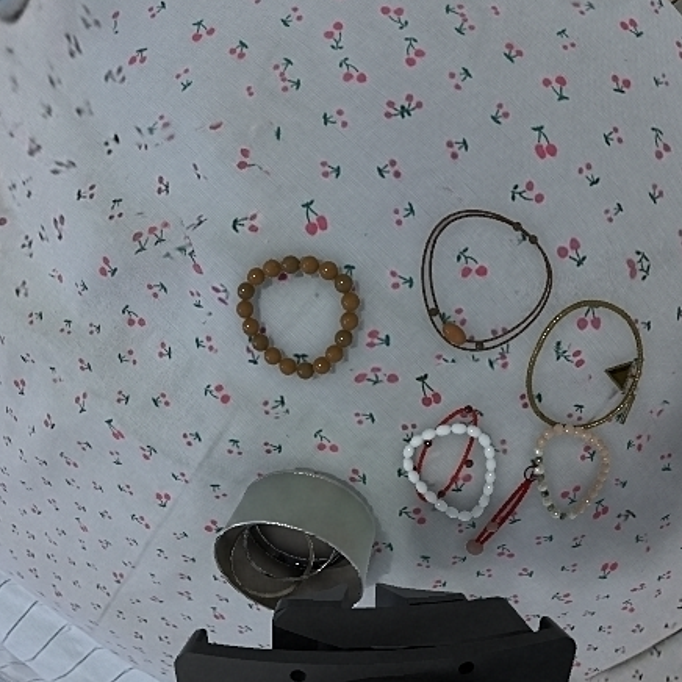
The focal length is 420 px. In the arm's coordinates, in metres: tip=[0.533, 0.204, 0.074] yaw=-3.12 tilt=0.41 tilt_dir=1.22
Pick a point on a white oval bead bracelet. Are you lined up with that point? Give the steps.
White oval bead bracelet: at (413, 474)
Where the gripper would land: (378, 484)
Error right in the image ~ 0.022 m
Error up in the image ~ 0.015 m
Image right, in the arm's axes = (cos(yaw), sin(yaw)) = (cos(-3.12), sin(-3.12)) = (-1.000, -0.022)
Image up, in the arm's axes = (-sin(yaw), cos(yaw)) = (0.022, -1.000)
Move = error right * image right + error up * image up = 0.022 * (-1.000, -0.022) + 0.015 * (0.022, -1.000) = (-0.022, -0.015) m
New position = tip + move = (0.533, 0.204) + (-0.022, -0.015) = (0.511, 0.189) m
Length of the move = sqrt((-0.022)**2 + (-0.015)**2) = 0.027 m
Lined up (within 0.02 m)? 0.027 >= 0.02, so no
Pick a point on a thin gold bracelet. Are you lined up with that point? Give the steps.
Thin gold bracelet: at (618, 371)
Where the gripper would land: (378, 484)
Error right in the image ~ 0.137 m
Error up in the image ~ 0.091 m
Image right, in the arm's axes = (cos(yaw), sin(yaw)) = (cos(-3.12), sin(-3.12)) = (-1.000, -0.022)
Image up, in the arm's axes = (-sin(yaw), cos(yaw)) = (0.022, -1.000)
Move = error right * image right + error up * image up = 0.137 * (-1.000, -0.022) + 0.091 * (0.022, -1.000) = (-0.135, -0.094) m
New position = tip + move = (0.533, 0.204) + (-0.135, -0.094) = (0.398, 0.110) m
Length of the move = sqrt((-0.135)**2 + (-0.094)**2) = 0.165 m
Lined up (within 0.02 m)? 0.165 >= 0.02, so no
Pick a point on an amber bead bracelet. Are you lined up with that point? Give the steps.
Amber bead bracelet: at (346, 318)
Where the gripper would land: (378, 484)
Error right in the image ~ -0.020 m
Error up in the image ~ 0.114 m
Image right, in the arm's axes = (cos(yaw), sin(yaw)) = (cos(-3.12), sin(-3.12)) = (-1.000, -0.022)
Image up, in the arm's axes = (-sin(yaw), cos(yaw)) = (0.022, -1.000)
Move = error right * image right + error up * image up = -0.020 * (-1.000, -0.022) + 0.114 * (0.022, -1.000) = (0.023, -0.114) m
New position = tip + move = (0.533, 0.204) + (0.023, -0.114) = (0.556, 0.090) m
Length of the move = sqrt(0.023**2 + (-0.114)**2) = 0.116 m
Lined up (within 0.02 m)? 0.116 >= 0.02, so no
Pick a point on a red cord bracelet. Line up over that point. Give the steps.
Red cord bracelet: at (474, 546)
Where the gripper would land: (378, 484)
Error right in the image ~ 0.069 m
Error up in the image ~ -0.042 m
Image right, in the arm's axes = (cos(yaw), sin(yaw)) = (cos(-3.12), sin(-3.12)) = (-1.000, -0.022)
Image up, in the arm's axes = (-sin(yaw), cos(yaw)) = (0.022, -1.000)
Move = error right * image right + error up * image up = 0.069 * (-1.000, -0.022) + (-0.042) * (0.022, -1.000) = (-0.070, 0.040) m
New position = tip + move = (0.533, 0.204) + (-0.070, 0.040) = (0.463, 0.244) m
Length of the move = sqrt((-0.070)**2 + 0.040**2) = 0.081 m
Lined up to begin with (within 0.02 m)? 0.081 >= 0.02, so no
